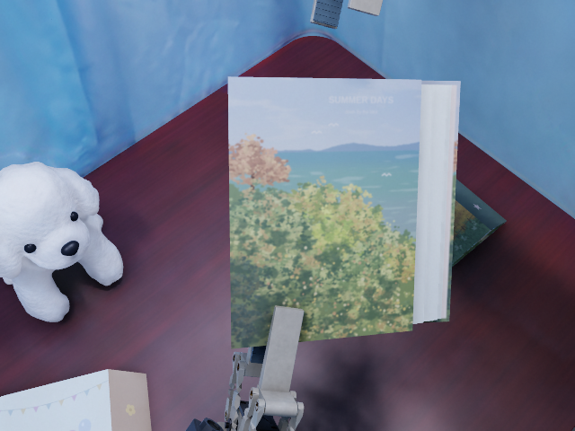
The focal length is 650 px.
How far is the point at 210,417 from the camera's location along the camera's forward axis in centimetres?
68.8

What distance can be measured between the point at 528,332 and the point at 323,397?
0.827ft

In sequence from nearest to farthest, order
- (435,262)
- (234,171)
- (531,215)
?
(234,171)
(435,262)
(531,215)

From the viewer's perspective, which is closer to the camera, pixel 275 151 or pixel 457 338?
pixel 275 151

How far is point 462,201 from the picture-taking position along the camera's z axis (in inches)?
32.41

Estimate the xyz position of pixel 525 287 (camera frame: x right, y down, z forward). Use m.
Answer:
(0.287, 0.087, 0.779)

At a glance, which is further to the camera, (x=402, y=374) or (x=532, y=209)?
(x=532, y=209)

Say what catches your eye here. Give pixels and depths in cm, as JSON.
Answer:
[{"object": "white plush dog", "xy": [67, 220], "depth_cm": 63.6}, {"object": "photo album", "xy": [353, 232], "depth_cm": 45.3}]

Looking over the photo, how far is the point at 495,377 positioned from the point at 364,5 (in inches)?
18.94

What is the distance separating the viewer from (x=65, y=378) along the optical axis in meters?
0.708

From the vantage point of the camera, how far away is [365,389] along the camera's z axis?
70.8cm

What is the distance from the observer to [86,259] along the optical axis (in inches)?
28.69

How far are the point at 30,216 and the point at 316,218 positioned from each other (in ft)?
1.010

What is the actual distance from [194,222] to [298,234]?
0.398m

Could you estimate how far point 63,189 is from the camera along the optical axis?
24.91 inches

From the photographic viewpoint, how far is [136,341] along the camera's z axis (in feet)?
2.402

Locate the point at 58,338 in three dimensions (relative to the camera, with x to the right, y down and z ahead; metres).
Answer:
(-0.259, 0.139, 0.733)

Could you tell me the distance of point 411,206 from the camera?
462 millimetres
